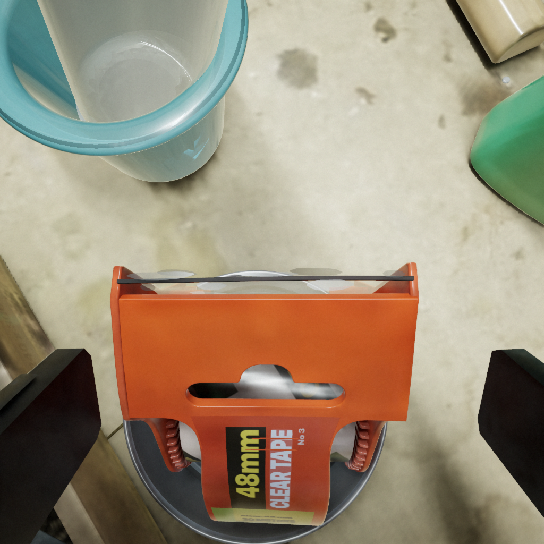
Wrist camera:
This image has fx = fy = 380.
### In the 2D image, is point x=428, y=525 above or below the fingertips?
Point x=428, y=525 appears below the fingertips in the 2D image.

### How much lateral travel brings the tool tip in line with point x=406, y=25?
Looks like 2.4 in to the right.

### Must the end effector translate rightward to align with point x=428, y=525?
Yes.

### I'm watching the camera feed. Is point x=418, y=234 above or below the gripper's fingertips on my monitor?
In the photo, point x=418, y=234 is above the gripper's fingertips.

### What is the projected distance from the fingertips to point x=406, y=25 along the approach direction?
4.7 in ahead.

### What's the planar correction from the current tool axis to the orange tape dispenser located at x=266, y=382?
Shift 0.2 in to the left and 0.5 in down.

